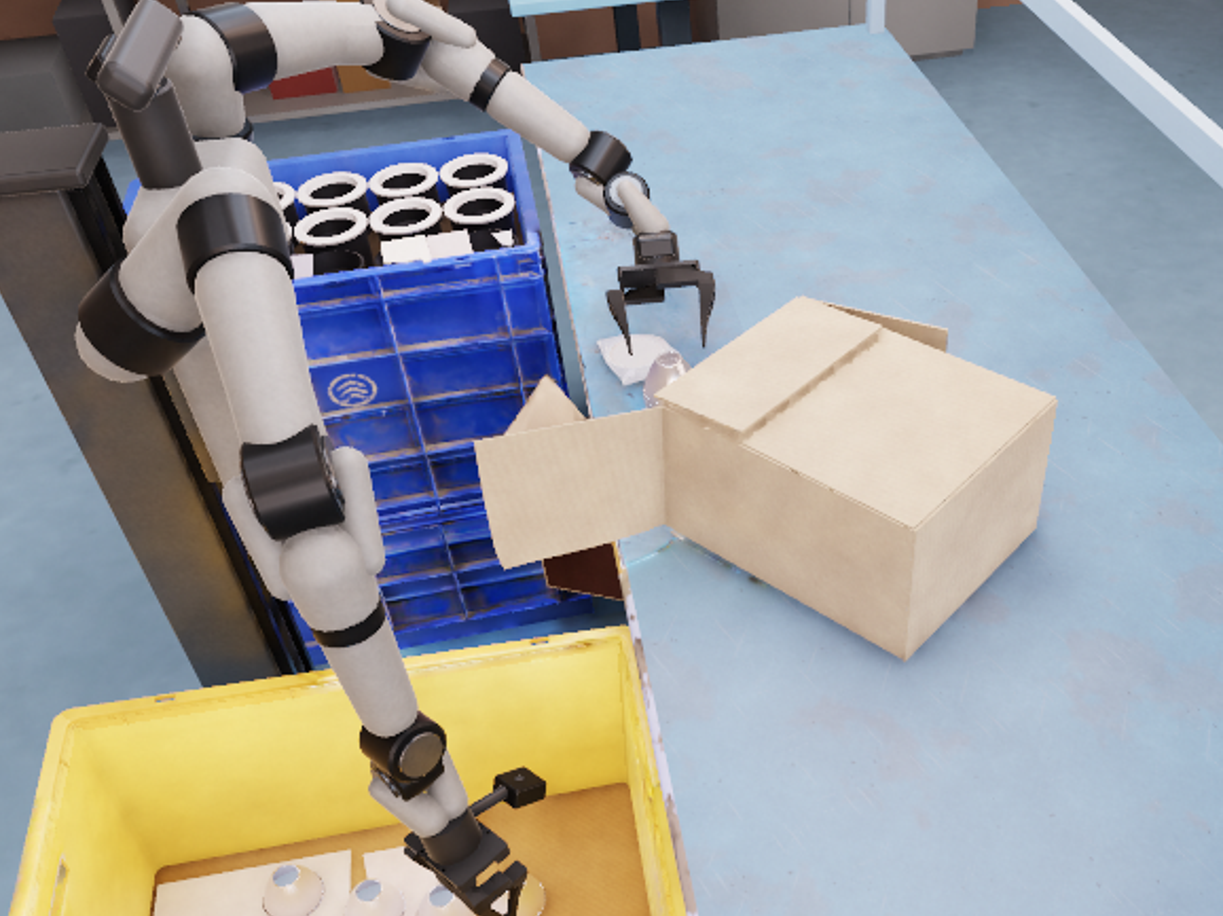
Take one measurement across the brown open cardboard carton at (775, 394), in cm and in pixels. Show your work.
True size ≈ 31.8 cm
Edges: (736, 566), (798, 298)
Size in pixels = sqrt((798 - 736)^2 + (566 - 298)^2) = 275 px
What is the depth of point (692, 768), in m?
1.16
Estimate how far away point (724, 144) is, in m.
2.13
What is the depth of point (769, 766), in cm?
116.2
